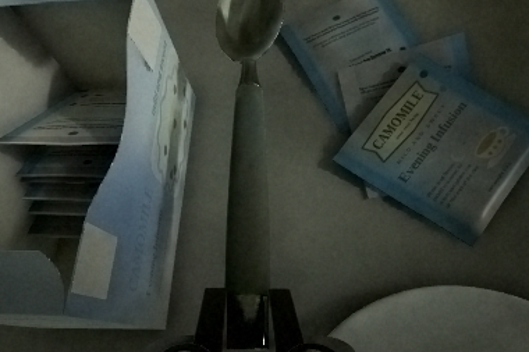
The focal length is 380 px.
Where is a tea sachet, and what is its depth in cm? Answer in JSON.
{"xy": [468, 149], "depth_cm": 18.0}
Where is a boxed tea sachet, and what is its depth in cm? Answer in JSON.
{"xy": [105, 113], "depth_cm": 17.2}
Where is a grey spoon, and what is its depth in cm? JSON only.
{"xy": [247, 34], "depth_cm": 16.8}
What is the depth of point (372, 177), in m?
0.18
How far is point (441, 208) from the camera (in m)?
0.18
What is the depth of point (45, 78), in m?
0.19
